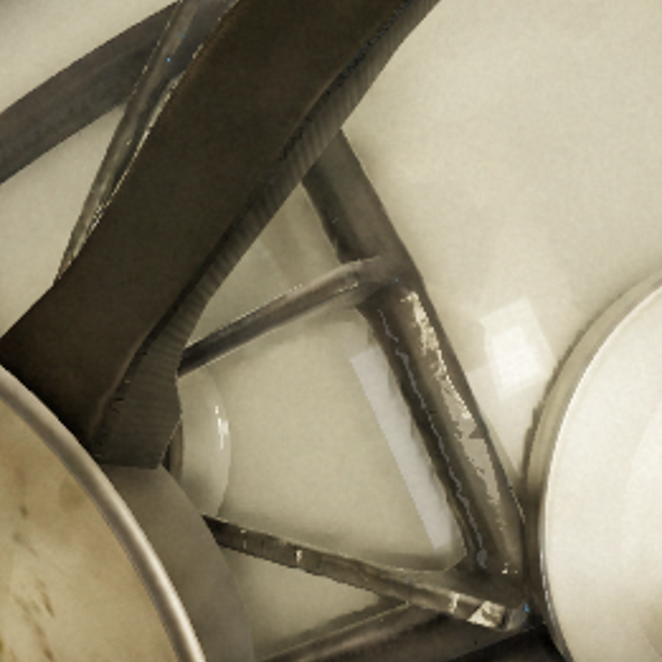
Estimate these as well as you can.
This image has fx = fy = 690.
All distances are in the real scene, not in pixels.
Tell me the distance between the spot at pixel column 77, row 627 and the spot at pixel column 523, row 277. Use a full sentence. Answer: The distance of the spot at pixel column 77, row 627 from the spot at pixel column 523, row 277 is about 154 mm.
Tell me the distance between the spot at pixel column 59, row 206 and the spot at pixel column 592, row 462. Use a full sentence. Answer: The distance of the spot at pixel column 59, row 206 from the spot at pixel column 592, row 462 is about 202 mm.
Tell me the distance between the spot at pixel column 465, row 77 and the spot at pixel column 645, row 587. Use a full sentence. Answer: The distance of the spot at pixel column 465, row 77 from the spot at pixel column 645, row 587 is about 156 mm.
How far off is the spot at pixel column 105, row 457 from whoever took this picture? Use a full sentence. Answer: The camera is separated from the spot at pixel column 105, row 457 by 102 mm.
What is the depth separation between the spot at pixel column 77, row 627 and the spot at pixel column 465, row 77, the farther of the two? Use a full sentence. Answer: Subtracting the depth of the spot at pixel column 77, row 627 from that of the spot at pixel column 465, row 77 gives 62 mm.
